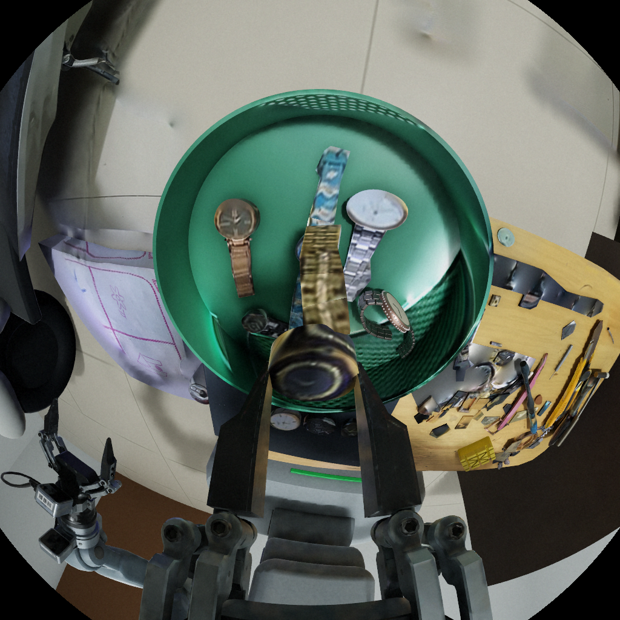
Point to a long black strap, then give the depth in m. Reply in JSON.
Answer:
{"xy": [534, 287], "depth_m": 0.199}

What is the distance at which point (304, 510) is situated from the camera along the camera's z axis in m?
0.470

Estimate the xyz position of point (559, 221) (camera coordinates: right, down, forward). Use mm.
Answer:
(541, -191, 357)

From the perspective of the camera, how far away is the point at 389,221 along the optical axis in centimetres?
17.9

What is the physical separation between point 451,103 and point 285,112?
37.9 cm

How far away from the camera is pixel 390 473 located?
0.199 ft

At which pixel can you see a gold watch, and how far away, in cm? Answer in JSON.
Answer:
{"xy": [302, 354], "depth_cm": 8.8}

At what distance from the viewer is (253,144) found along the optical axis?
0.577ft

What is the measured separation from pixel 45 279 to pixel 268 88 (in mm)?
982

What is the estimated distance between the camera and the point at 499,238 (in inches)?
7.34

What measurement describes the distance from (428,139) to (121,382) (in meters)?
1.085

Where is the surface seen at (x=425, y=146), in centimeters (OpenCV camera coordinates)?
(7.9, -11.1, 14.1)

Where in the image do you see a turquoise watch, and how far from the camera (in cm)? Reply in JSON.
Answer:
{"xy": [330, 164], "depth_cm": 17.6}

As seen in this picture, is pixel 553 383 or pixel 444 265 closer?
pixel 444 265

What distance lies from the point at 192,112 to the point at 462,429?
28.08 inches

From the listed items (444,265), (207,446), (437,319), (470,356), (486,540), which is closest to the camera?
(444,265)

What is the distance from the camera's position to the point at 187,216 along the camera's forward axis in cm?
20.4

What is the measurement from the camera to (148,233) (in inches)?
19.31

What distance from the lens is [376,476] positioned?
0.197ft

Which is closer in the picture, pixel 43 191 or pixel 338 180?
pixel 338 180

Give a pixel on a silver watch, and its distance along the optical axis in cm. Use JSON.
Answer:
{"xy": [363, 208], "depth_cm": 17.7}
